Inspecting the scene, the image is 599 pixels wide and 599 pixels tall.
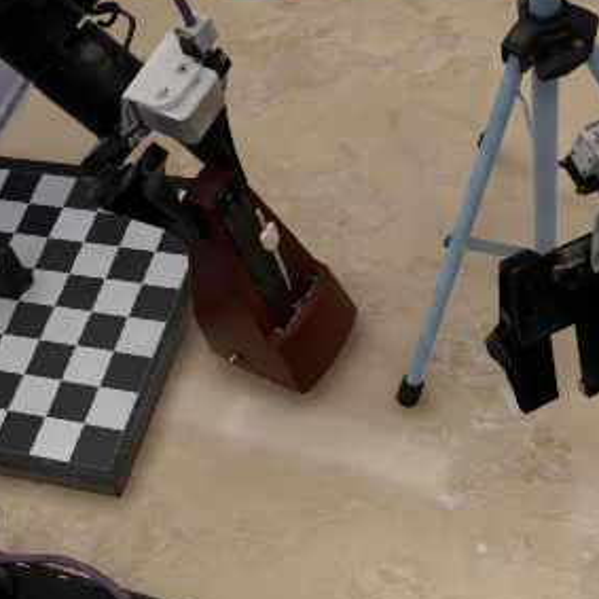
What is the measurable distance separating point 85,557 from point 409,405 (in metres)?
0.282

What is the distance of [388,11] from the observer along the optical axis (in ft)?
3.994

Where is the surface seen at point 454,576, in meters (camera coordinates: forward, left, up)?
(0.863, -0.114, -0.205)

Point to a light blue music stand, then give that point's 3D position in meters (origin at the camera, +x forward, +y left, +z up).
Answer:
(538,41), at (0.758, -0.152, 0.163)

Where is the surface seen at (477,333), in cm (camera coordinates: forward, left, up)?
(98.0, -14.8, -2.8)

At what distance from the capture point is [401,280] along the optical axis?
40.34 inches

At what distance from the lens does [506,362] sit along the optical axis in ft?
2.442

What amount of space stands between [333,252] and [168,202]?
28.6cm

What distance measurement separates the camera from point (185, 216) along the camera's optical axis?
2.677ft

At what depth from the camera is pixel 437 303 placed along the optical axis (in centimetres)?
88.4

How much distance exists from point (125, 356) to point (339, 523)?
0.237m

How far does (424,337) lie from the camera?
0.904 meters

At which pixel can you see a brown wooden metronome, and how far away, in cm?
[261,286], 89.2 cm

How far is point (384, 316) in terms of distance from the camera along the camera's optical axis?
1.006m

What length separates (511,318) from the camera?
2.186ft
